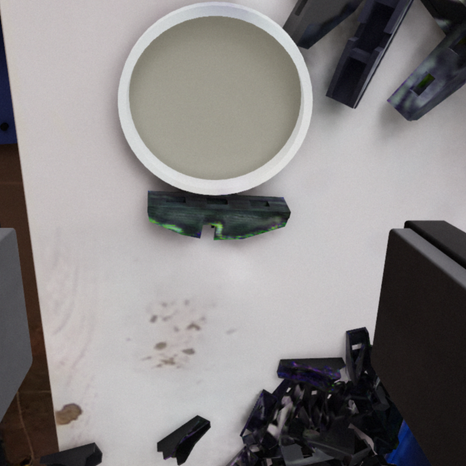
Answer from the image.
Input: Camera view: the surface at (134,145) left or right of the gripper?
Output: Left, judging by the image.
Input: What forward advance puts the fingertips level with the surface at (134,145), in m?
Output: Approx. 0.133 meters.
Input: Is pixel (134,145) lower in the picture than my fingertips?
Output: No.
